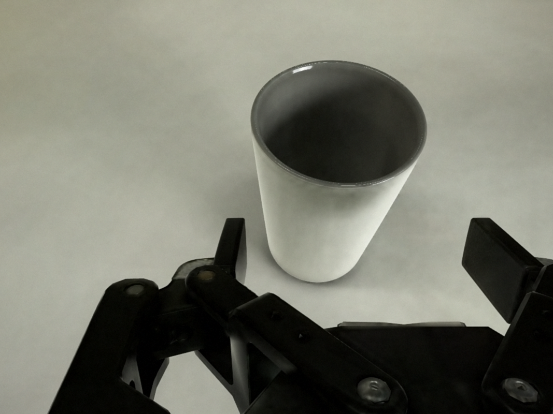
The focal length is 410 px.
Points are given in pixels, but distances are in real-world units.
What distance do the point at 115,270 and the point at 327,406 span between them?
9.73 inches

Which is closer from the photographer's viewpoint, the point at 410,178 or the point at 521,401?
the point at 521,401

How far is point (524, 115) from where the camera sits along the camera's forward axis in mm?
377

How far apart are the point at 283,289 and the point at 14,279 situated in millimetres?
188

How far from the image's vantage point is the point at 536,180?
0.336 meters

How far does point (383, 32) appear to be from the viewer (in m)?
0.444

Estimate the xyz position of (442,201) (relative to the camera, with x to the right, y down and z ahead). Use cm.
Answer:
(13.3, -0.5, 32.3)

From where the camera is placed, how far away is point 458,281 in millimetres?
286

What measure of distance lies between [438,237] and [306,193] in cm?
16.7

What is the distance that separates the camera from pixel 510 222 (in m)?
0.313

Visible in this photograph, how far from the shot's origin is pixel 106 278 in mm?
284

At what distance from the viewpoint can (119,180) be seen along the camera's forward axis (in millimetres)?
331

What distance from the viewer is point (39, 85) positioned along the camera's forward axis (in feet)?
1.284

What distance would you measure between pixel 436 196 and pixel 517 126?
0.120m

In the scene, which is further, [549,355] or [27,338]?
[27,338]

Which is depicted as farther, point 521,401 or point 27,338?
point 27,338

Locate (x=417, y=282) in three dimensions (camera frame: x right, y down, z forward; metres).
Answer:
(0.099, 0.053, 0.285)

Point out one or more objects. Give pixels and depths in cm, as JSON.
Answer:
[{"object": "white cup", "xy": [351, 152], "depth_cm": 26.1}]
